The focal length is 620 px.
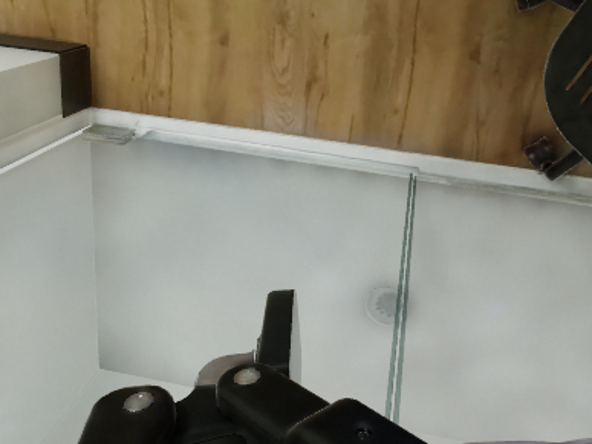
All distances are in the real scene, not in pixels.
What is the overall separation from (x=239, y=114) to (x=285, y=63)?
0.160 m

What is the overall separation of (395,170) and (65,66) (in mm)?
754

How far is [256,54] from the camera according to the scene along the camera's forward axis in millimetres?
1345

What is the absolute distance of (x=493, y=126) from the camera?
130.1cm

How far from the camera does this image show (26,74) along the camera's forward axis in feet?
4.006

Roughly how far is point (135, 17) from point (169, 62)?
4.70 inches

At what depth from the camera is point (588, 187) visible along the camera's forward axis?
4.269 feet

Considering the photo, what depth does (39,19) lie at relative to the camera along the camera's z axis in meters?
1.416

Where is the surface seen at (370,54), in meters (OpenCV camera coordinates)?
(0.159, -0.356, 1.294)

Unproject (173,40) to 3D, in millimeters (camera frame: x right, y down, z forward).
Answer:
(-272, -405, 1371)

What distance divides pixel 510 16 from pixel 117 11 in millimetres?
845

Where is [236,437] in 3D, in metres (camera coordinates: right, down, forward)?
(-0.010, 0.037, 0.111)

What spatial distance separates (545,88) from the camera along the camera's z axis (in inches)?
31.19

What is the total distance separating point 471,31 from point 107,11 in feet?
2.610

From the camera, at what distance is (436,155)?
135.2cm

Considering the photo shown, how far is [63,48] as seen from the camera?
4.435ft

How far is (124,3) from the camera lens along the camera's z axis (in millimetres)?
1360
